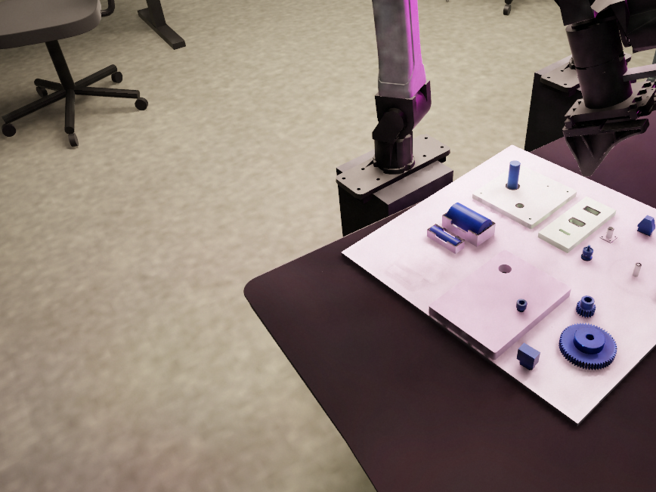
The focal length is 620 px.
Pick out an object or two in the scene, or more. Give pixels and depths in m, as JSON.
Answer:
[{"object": "thick blue cylinder", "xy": [459, 217], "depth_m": 0.884}, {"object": "large blue gear", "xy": [596, 344], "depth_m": 0.704}]

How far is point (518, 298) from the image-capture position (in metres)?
0.78

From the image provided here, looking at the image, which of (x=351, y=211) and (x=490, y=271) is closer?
(x=490, y=271)

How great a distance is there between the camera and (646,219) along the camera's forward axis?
2.779ft

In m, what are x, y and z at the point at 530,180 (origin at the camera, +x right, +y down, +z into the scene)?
(0.314, -0.102, 0.965)

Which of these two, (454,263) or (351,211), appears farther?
(351,211)

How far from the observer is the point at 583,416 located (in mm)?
660

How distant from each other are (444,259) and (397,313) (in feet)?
0.37

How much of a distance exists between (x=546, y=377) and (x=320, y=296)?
0.992 ft

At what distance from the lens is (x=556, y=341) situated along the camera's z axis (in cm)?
73.8

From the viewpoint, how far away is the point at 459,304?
0.78 metres

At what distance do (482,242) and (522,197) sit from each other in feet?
0.38

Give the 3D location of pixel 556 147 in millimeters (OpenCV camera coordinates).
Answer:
(387, -166, 1051)

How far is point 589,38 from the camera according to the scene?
73.6cm

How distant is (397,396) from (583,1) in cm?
49.6

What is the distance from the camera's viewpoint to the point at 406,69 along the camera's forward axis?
2.929 feet

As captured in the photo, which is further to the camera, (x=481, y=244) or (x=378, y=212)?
(x=378, y=212)

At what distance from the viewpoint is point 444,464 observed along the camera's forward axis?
2.105 feet
